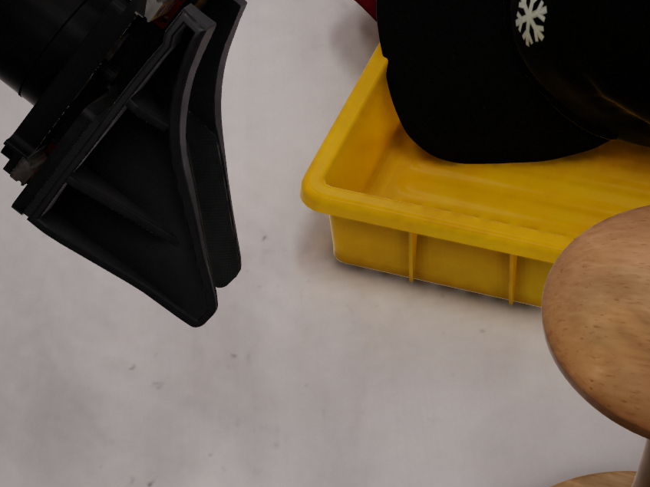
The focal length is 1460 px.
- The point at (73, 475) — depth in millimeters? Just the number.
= 748
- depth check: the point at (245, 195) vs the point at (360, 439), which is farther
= point at (245, 195)
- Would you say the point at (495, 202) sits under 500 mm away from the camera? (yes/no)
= No
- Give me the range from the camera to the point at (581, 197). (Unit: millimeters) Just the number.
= 886
